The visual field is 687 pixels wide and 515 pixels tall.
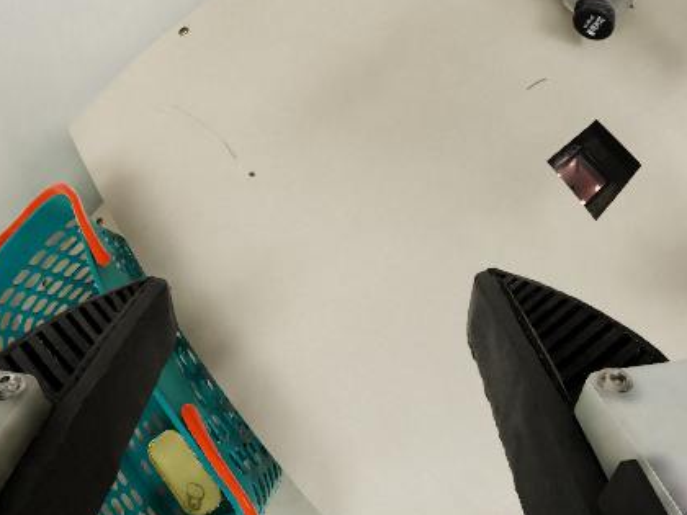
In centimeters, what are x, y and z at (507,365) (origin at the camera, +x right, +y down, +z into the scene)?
(3.5, 2.3, 8.5)

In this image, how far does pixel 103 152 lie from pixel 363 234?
0.283 meters

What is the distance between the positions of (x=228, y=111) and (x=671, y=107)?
0.420 m

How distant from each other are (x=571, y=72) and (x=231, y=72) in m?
0.318

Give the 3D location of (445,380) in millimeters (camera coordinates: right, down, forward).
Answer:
(74, 88, 294)

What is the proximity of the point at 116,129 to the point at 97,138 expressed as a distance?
2.7cm

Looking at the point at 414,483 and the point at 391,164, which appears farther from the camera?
the point at 391,164

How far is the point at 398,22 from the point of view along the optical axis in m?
0.360

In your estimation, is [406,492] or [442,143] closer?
[406,492]

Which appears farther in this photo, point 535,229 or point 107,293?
point 535,229

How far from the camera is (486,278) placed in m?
0.112

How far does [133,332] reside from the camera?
94 millimetres

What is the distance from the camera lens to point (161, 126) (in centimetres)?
37.7

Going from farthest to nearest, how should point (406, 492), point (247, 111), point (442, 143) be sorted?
point (247, 111)
point (442, 143)
point (406, 492)

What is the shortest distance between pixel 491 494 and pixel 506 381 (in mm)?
249

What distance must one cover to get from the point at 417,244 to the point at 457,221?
3.5 cm

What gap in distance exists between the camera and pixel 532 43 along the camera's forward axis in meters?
0.337

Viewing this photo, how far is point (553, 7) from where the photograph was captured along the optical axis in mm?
342

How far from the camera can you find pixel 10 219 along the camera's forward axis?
0.431m

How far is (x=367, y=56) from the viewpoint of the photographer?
1.170 ft

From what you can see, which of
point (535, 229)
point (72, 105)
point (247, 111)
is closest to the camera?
point (535, 229)

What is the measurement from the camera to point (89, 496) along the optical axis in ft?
0.207

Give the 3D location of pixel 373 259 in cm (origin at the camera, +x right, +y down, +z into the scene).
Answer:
(2.3, 0.1, 32.0)
